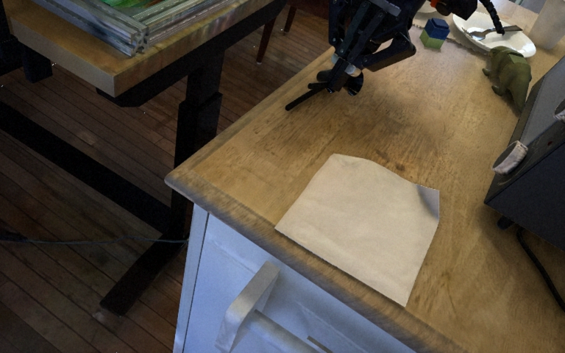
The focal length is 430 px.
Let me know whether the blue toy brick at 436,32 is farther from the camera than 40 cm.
yes

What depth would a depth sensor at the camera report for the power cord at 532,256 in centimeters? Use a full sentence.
The power cord at 532,256 appears at a camera distance of 48.2 cm.

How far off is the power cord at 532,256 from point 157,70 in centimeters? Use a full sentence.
Point 157,70 and the power cord at 532,256 are 58.3 cm apart.

